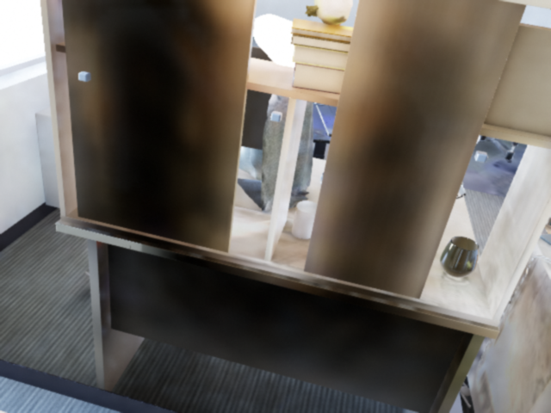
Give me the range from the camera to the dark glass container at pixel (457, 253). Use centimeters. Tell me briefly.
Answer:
In camera coordinates, the dark glass container at pixel (457, 253) has a depth of 133 centimetres.
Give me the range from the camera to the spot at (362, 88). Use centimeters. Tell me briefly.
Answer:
In camera coordinates, the spot at (362, 88) has a depth of 106 centimetres.
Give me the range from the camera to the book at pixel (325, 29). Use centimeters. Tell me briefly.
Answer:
In camera coordinates, the book at pixel (325, 29) has a depth of 109 centimetres.
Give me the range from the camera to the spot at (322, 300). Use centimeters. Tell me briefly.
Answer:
In camera coordinates, the spot at (322, 300) has a depth of 142 centimetres.
